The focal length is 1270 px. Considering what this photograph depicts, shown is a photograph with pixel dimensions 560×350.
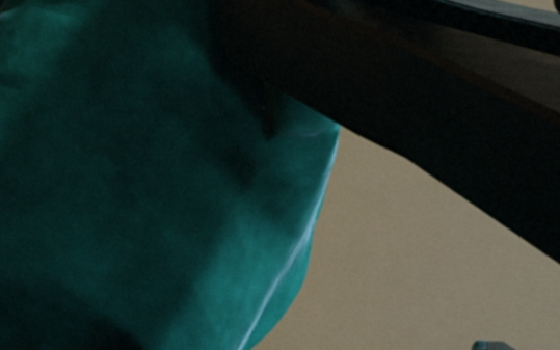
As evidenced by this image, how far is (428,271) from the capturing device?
0.437 m

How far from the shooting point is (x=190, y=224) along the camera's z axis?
0.459 ft

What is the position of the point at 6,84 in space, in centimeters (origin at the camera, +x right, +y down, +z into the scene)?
(-2.9, -1.0, 13.8)

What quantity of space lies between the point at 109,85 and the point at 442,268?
1.017 feet

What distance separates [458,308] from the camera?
0.435 m

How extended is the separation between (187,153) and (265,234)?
1.6 cm

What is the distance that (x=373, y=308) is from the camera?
1.452ft

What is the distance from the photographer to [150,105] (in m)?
0.139

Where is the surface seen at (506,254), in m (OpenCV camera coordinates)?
(0.077, 0.027, 0.430)

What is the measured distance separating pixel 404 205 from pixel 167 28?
0.305 m

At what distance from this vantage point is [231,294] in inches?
5.77

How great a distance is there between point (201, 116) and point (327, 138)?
0.048ft

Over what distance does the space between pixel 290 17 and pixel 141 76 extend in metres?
0.025

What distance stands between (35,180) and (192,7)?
2.5 cm

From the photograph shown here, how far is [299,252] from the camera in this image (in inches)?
6.52

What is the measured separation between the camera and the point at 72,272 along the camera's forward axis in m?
0.134

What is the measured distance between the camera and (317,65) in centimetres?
11.6

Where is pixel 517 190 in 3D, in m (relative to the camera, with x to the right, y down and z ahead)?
(0.016, 0.001, 0.086)
